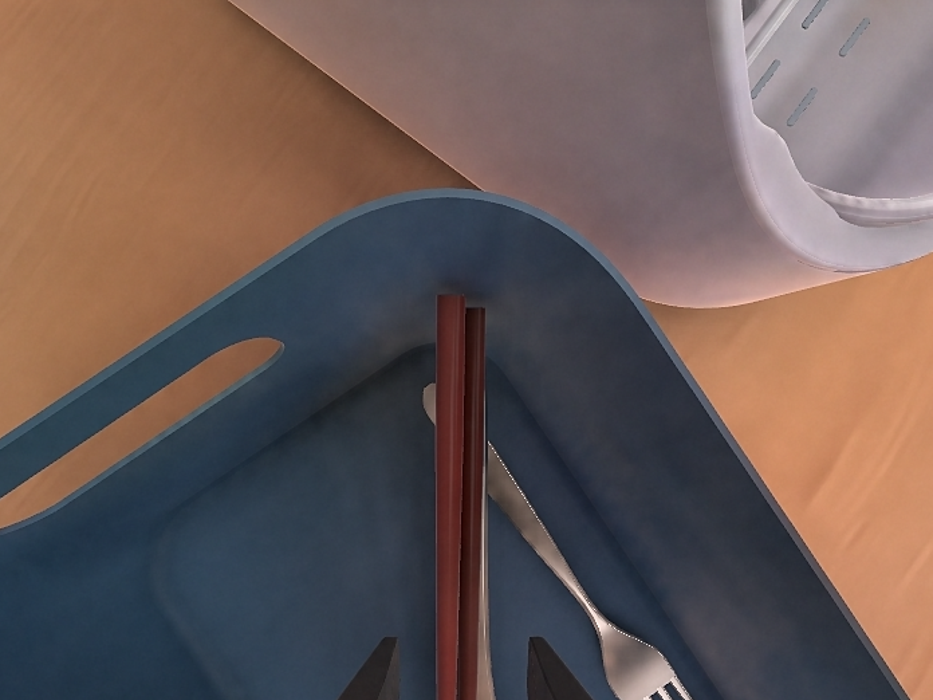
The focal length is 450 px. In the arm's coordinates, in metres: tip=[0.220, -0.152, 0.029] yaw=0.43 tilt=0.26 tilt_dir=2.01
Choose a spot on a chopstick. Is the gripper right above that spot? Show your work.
Chopstick: pixel (453, 456)
Going straight down, the gripper lands at: (462, 603)
Error right in the image ~ -0.002 m
Error up in the image ~ 0.043 m
Image right, in the arm's axes = (cos(yaw), sin(yaw)) = (cos(0.43), sin(0.43)) = (0.909, 0.417)
Image up, in the arm's axes = (-sin(yaw), cos(yaw)) = (-0.417, 0.909)
Move = error right * image right + error up * image up = -0.002 * (0.909, 0.417) + 0.043 * (-0.417, 0.909) = (-0.020, 0.038) m
New position = tip + move = (0.220, -0.152) + (-0.020, 0.038) = (0.200, -0.114) m
Length of the move = sqrt((-0.020)**2 + 0.038**2) = 0.043 m
Lined up (within 0.02 m)? 0.043 >= 0.02, so no
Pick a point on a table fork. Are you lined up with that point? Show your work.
Table fork: pixel (650, 672)
Going straight down, the gripper lands at: (462, 603)
Error right in the image ~ 0.068 m
Error up in the image ~ -0.044 m
Image right, in the arm's axes = (cos(yaw), sin(yaw)) = (cos(0.43), sin(0.43)) = (0.909, 0.417)
Image up, in the arm's axes = (-sin(yaw), cos(yaw)) = (-0.417, 0.909)
Move = error right * image right + error up * image up = 0.068 * (0.909, 0.417) + (-0.044) * (-0.417, 0.909) = (0.080, -0.012) m
New position = tip + move = (0.220, -0.152) + (0.080, -0.012) = (0.300, -0.164) m
Length of the move = sqrt(0.080**2 + (-0.012)**2) = 0.081 m
Lined up (within 0.02 m)? 0.081 >= 0.02, so no
